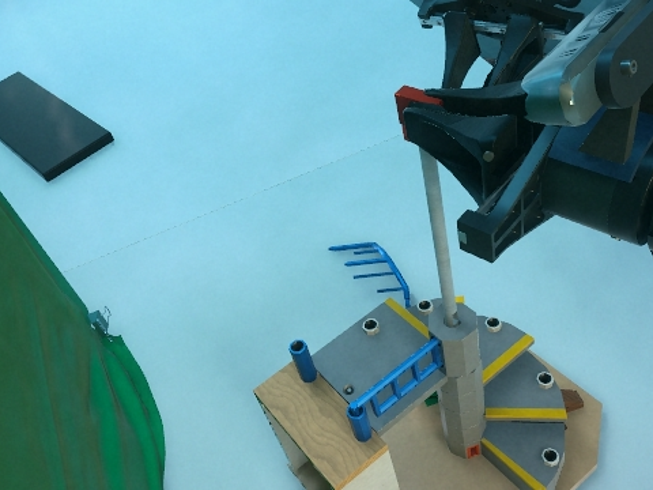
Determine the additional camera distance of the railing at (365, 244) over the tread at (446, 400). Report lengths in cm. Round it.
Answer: 31 cm
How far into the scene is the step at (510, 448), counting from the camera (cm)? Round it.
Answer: 62 cm
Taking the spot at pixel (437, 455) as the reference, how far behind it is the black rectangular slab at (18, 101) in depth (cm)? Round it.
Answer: 69 cm
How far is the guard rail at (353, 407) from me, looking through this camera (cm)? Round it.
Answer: 51 cm
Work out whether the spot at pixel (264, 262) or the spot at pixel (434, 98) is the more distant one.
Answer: The spot at pixel (264, 262)
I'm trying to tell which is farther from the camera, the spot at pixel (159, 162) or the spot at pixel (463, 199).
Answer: The spot at pixel (159, 162)
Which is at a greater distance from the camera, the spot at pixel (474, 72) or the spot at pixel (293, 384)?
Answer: The spot at pixel (474, 72)
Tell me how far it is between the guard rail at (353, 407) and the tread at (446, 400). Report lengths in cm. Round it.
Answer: 12 cm
